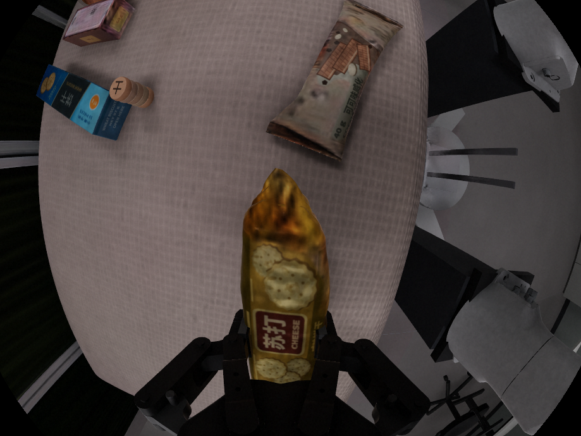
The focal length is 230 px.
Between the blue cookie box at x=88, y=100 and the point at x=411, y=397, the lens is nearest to the point at x=411, y=397.
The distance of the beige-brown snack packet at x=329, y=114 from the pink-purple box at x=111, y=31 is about 12 inches.
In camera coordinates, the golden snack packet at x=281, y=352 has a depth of 5 inches.
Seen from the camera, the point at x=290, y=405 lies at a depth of 3 inches.
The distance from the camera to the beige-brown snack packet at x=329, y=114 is 7 inches.
